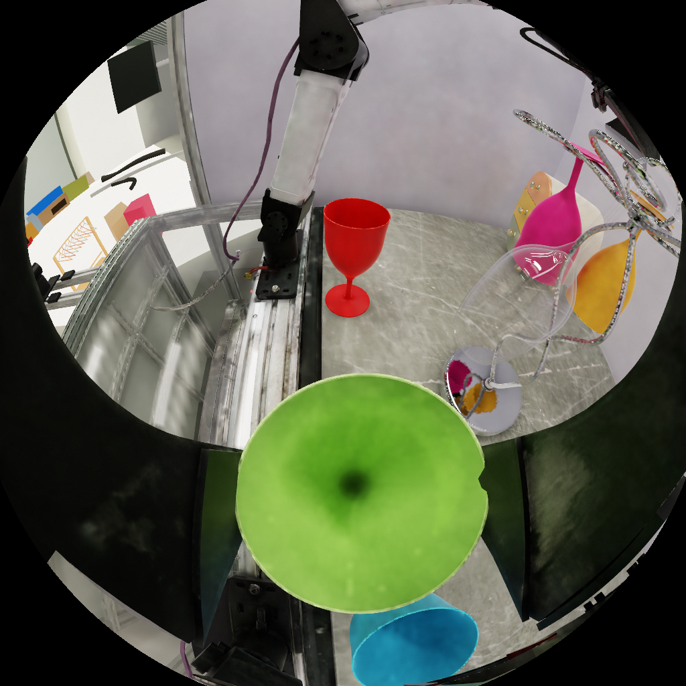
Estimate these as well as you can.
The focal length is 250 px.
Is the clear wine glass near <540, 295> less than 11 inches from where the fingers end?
Yes
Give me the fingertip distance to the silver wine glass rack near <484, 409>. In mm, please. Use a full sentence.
From the fingertips, the distance to the silver wine glass rack near <484, 409> comes to 292 millimetres.
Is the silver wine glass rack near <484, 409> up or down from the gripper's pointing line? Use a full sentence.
For pointing at the silver wine glass rack near <484, 409>, the required vertical shift in the end effector's frame is down.
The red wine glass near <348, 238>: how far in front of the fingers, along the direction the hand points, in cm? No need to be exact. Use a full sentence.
The red wine glass near <348, 238> lies ahead of the gripper tips, along the gripper axis, by 22 centimetres.
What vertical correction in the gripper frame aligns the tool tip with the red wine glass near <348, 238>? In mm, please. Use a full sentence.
The up/down move of the end effector in its own frame that lines it up with the red wine glass near <348, 238> is 108 millimetres up.
